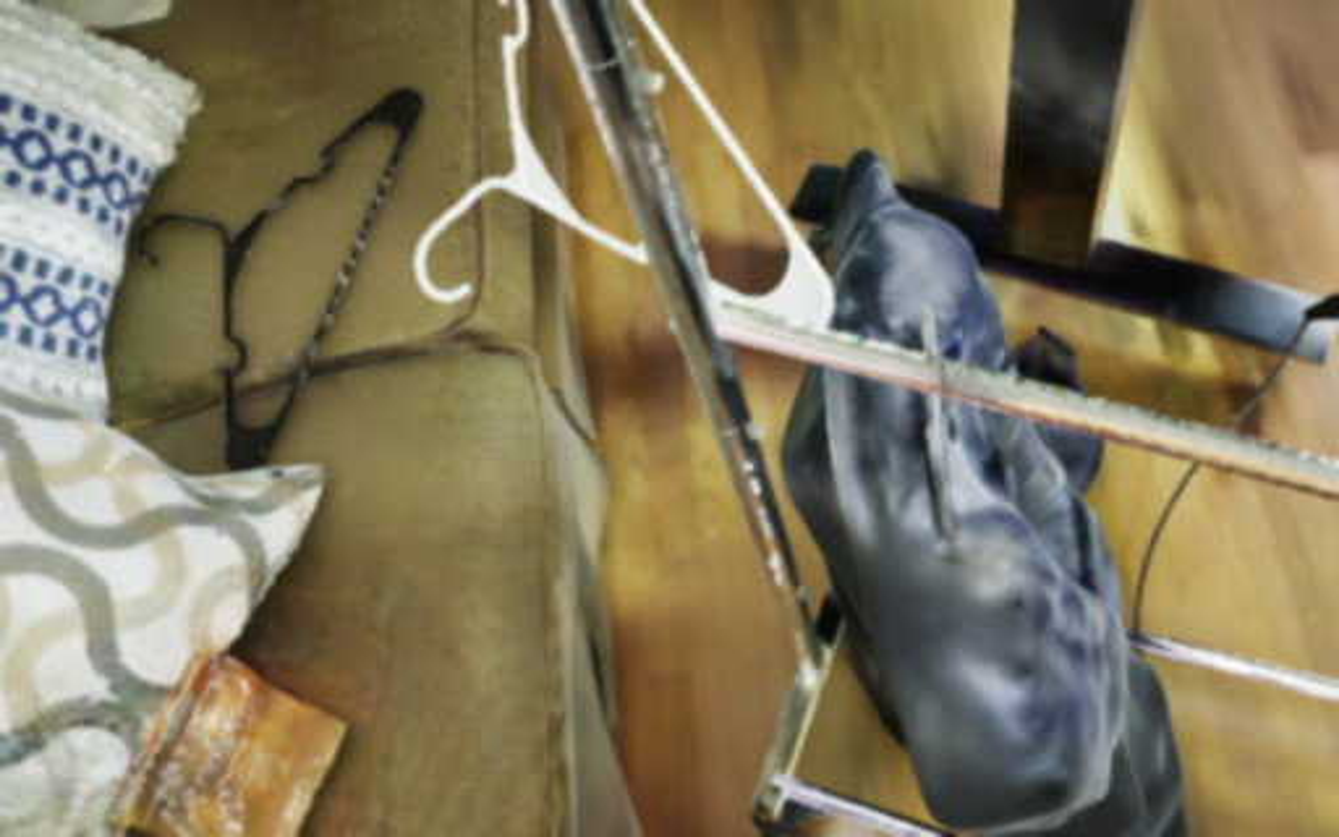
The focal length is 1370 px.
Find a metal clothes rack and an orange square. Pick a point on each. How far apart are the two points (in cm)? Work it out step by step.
Metal clothes rack: at (613, 100), depth ≈ 54.4 cm
Orange square: at (254, 741), depth ≈ 106.9 cm
Gap in the image plane ≈ 48.3 cm
Depth gap = 106.9 - 54.4 = 52.5 cm
Total distance = √(gap in the image plane² + depth gap²) = √(48.3² + 52.5²) = 71.3 cm
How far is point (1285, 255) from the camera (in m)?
1.625
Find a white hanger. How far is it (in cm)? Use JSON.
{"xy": [806, 283], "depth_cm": 80.3}
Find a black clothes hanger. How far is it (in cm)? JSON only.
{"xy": [239, 445], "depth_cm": 122.7}
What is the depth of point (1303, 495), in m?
1.504
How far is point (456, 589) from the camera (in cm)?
112.7
